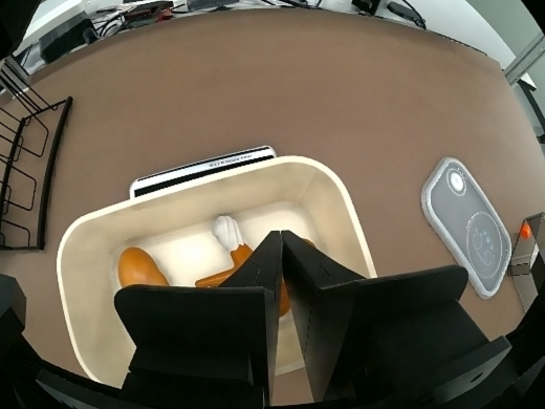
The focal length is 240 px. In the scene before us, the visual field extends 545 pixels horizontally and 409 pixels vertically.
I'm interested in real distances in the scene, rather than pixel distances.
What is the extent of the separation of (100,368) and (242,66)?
1.152 ft

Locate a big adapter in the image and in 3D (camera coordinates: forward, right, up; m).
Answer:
[370, 0], at (0.330, 0.197, 0.406)

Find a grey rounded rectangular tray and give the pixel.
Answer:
(466,223)

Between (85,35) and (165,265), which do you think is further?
(85,35)

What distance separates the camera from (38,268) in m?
0.190

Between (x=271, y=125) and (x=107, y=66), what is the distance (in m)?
0.297

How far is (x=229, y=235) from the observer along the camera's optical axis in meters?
0.165

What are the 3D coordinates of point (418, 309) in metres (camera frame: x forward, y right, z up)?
(0.039, 0.029, -0.021)

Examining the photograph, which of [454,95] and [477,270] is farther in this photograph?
[454,95]

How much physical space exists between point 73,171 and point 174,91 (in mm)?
165

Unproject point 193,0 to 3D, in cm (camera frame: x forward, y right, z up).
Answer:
(32.3, -14.7, 38.6)

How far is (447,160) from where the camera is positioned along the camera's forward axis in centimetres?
25.6

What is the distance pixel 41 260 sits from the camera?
19.3cm

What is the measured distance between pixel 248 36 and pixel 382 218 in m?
0.317

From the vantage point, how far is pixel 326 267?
0.222ft

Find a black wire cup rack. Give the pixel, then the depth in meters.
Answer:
(26, 193), 0.210 meters

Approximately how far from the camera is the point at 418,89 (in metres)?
0.301

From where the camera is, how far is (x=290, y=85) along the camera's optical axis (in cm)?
27.7

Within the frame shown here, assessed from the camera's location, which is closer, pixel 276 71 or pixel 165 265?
pixel 165 265

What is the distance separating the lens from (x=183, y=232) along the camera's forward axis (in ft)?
0.596
